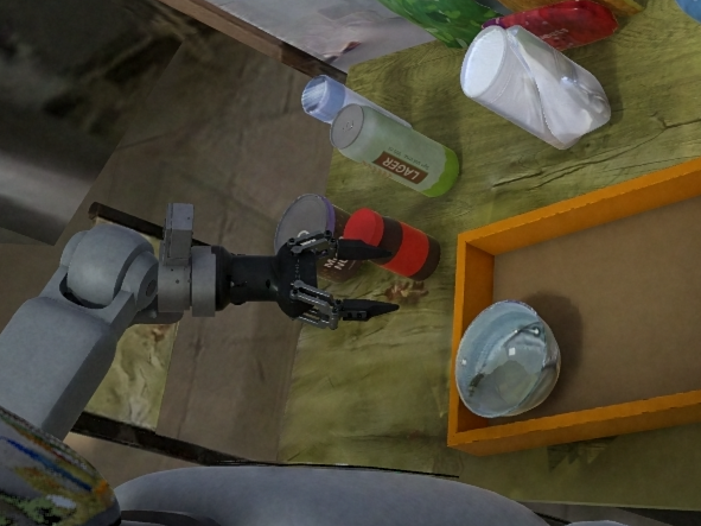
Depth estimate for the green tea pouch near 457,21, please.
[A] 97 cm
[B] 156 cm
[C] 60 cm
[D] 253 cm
B
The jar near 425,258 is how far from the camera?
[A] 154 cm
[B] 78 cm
A
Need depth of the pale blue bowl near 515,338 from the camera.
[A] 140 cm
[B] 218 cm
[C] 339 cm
A
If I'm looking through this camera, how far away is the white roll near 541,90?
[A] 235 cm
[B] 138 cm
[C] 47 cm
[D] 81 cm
B
